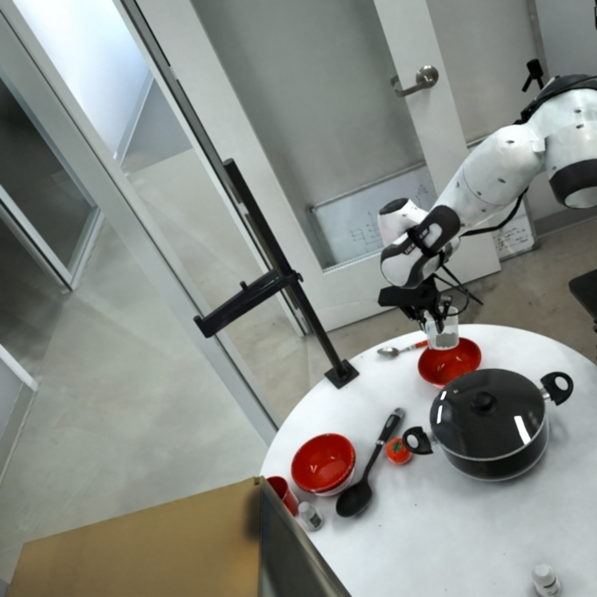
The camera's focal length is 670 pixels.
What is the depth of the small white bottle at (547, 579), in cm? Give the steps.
Actual span ≈ 4.0 cm
Edges: (535, 583), (556, 577)
Span in pixels = sqrt((556 - 535)^2 + (583 - 577)^2) = 22 px
Depth = focal length * actual span / span in pixels = 670 * 4.0 / 22 = 121.8 cm
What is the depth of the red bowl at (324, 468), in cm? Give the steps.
Actual span ≈ 16.3 cm
Edges: (291, 477), (353, 446)
Span in pixels = sqrt((353 - 291)^2 + (477 - 446)^2) = 69 px
Depth = focal length * actual span / span in pixels = 670 * 16.3 / 69 = 158.3 cm
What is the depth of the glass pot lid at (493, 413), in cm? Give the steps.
Actual span ≈ 24.6 cm
Edges: (430, 426), (545, 403)
Span in pixels = sqrt((545 - 430)^2 + (426 - 403)^2) = 117 px
Depth = focal length * actual span / span in pixels = 670 * 24.6 / 117 = 140.9 cm
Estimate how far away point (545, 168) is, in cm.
110.2
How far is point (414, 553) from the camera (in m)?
1.412
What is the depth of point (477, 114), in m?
2.753
